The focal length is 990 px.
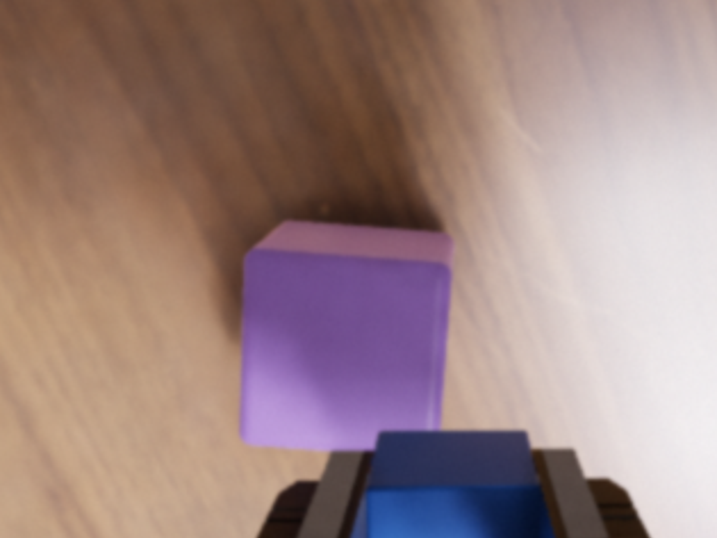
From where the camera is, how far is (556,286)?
0.768 feet

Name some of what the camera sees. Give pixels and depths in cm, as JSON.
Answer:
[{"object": "small blue cube", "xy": [442, 484], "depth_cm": 14.0}, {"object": "purple block", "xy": [347, 306], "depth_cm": 19.8}]

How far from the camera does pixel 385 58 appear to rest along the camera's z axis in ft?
0.75

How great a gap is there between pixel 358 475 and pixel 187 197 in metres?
0.11

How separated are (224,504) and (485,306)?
0.08 meters

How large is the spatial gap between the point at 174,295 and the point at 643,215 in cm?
11.3

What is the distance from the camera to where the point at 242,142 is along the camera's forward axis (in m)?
0.24

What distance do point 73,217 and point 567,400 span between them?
126 mm

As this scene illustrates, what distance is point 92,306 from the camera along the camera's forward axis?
0.25m

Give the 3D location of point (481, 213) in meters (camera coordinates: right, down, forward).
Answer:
(0.029, -0.013, 0.233)

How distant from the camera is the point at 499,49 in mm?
225

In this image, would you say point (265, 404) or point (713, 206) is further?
point (713, 206)

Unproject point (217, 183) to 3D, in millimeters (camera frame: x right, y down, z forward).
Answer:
(-33, -20, 238)

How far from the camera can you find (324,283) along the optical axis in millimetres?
198

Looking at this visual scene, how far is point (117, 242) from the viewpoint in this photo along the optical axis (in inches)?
9.60

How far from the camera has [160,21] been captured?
232 millimetres
